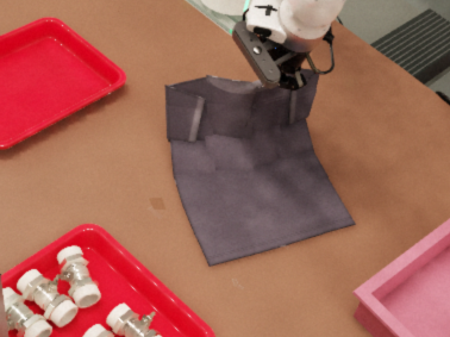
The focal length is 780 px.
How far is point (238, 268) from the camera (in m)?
1.414
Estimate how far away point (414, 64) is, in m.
2.432
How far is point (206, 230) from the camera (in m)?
1.449
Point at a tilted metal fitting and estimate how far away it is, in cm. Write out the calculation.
Pixel: (82, 279)
Endpoints: (67, 257), (88, 307)
Size in the image = sqrt((88 - 67)^2 + (307 - 257)^2) = 54 px
Real size: about 9.0 cm
Distance from the camera = focal length * real size / size in the image = 780 * 9.0 / 54 = 130.0 cm
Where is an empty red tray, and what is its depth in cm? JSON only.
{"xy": [68, 70], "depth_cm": 165.3}
